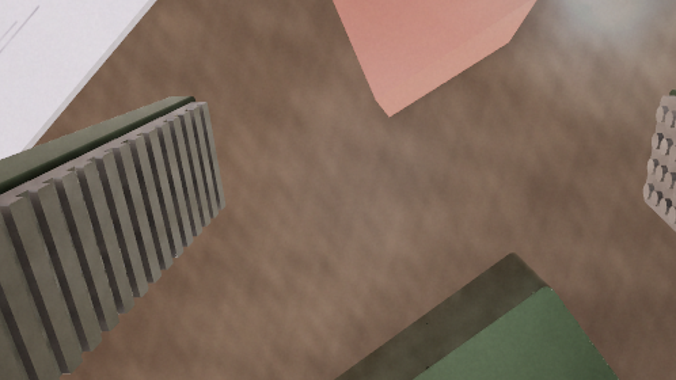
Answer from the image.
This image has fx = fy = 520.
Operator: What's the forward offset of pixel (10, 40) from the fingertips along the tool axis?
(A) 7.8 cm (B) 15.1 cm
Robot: (B) 15.1 cm
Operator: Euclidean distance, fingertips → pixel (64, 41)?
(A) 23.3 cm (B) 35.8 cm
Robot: (A) 23.3 cm
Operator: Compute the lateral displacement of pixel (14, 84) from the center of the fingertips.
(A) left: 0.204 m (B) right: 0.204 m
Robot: (A) left: 0.204 m
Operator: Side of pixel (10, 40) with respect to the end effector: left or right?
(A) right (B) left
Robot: (B) left
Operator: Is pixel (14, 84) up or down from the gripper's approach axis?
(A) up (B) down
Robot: (B) down
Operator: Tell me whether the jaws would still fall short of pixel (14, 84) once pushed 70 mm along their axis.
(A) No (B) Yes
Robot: (B) Yes
